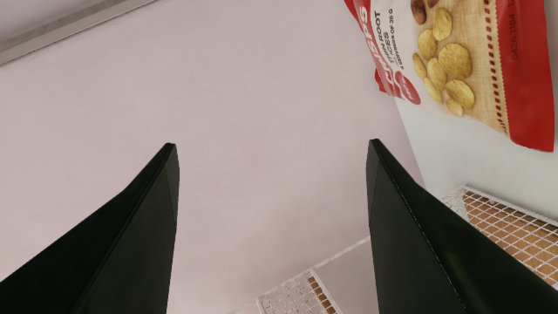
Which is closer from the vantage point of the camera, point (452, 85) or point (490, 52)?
point (490, 52)

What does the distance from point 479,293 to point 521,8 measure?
306mm

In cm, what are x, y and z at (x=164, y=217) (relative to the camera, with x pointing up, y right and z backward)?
(-1.7, -3.3, -10.9)

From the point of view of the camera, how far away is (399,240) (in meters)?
0.095

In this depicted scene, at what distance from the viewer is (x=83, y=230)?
0.083 meters

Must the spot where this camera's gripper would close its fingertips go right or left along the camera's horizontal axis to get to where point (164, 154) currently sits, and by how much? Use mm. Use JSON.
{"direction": "left", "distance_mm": 32}

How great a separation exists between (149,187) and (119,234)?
0.018 m

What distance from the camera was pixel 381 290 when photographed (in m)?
0.111

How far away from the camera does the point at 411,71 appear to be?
0.414m

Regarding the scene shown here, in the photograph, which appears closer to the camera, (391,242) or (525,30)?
(391,242)

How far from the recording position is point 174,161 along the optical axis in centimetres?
11.9

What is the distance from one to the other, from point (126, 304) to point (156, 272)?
0.060 feet

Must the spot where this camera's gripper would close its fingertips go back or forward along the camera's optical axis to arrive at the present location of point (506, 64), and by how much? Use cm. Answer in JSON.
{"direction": "forward", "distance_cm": 19.0}

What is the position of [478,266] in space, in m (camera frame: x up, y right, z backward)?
(-0.021, 0.038, -0.073)

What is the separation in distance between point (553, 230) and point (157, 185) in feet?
1.430

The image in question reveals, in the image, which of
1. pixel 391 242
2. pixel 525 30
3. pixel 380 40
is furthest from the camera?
pixel 380 40

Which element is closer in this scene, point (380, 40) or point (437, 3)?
point (437, 3)

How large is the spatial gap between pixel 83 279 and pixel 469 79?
1.170 feet

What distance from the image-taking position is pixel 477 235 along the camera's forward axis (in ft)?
0.264

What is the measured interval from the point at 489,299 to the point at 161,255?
0.265 ft

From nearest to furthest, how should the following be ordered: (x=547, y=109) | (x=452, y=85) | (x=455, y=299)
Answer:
(x=455, y=299), (x=547, y=109), (x=452, y=85)

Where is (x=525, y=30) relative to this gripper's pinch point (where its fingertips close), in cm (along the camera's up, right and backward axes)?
(10.5, 19.4, -17.2)

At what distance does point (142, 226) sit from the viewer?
0.093m

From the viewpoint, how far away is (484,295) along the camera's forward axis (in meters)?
0.067

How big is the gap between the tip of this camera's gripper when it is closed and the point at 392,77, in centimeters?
39.4

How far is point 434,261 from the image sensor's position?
0.249 feet

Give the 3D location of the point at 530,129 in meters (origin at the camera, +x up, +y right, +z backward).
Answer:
(0.025, 0.226, -0.344)
